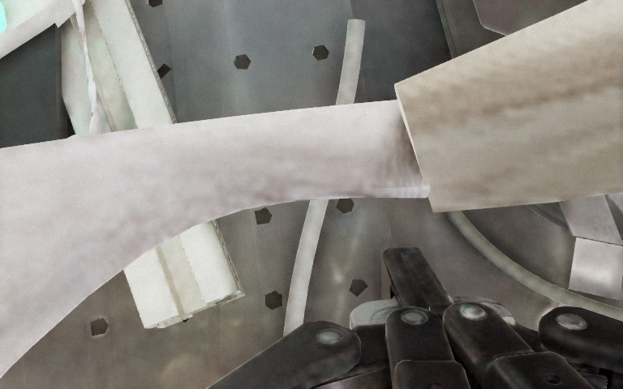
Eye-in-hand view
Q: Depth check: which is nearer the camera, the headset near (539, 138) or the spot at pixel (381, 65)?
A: headset near (539, 138)
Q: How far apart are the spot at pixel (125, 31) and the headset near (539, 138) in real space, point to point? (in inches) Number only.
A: 6.1
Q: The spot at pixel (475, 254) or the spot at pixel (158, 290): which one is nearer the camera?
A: spot at pixel (158, 290)
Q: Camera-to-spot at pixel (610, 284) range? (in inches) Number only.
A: 7.7
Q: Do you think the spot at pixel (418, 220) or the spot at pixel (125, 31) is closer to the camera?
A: spot at pixel (125, 31)
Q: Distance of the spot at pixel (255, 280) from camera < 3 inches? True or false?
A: False
